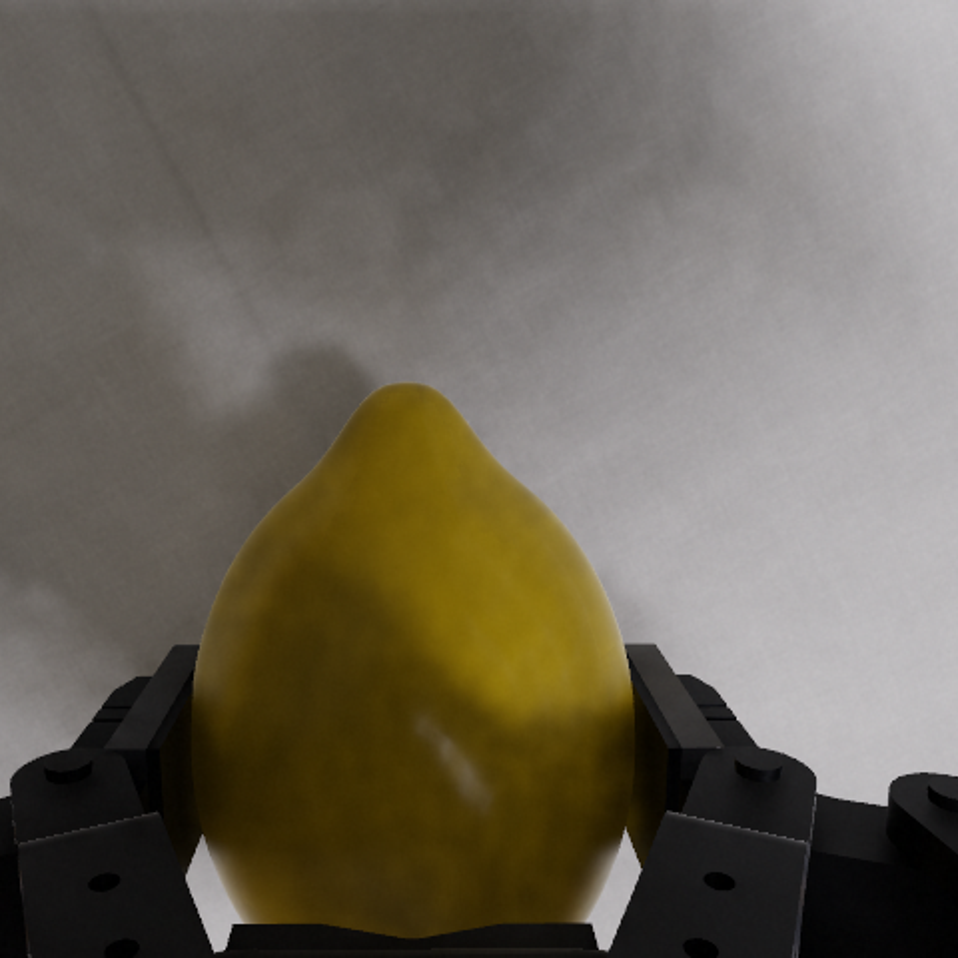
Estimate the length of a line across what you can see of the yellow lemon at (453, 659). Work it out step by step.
True span ≈ 5.5 cm
Endpoints: (197, 659), (626, 659)
Span in pixels = 626 - 197 = 429 px
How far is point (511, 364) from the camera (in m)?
0.186
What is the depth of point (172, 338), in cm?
18.6
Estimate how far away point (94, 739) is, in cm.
12.4
